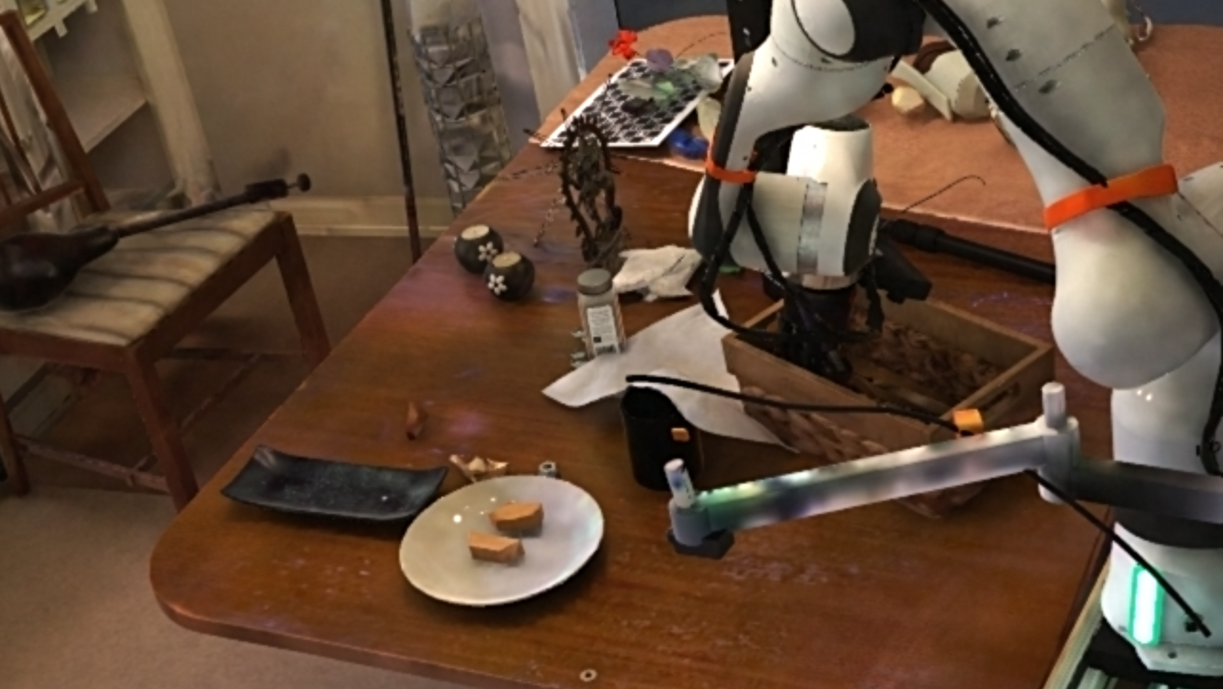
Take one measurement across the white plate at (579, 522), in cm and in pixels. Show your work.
Real size ≈ 21.9 cm
Opposite edges: (401, 565), (602, 515)
Apparent size = √((602 − 401)² + (565 − 515)²) = 207 px
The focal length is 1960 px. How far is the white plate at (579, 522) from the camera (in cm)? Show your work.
Distance from the camera = focal length × real size / apparent size = 1960 × 21.9 / 207 = 207.4 cm
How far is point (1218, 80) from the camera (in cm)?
269.2
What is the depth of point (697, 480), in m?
2.141
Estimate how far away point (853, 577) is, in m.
1.955
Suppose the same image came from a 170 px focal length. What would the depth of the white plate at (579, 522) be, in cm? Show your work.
Distance from the camera = focal length × real size / apparent size = 170 × 21.9 / 207 = 18.0 cm
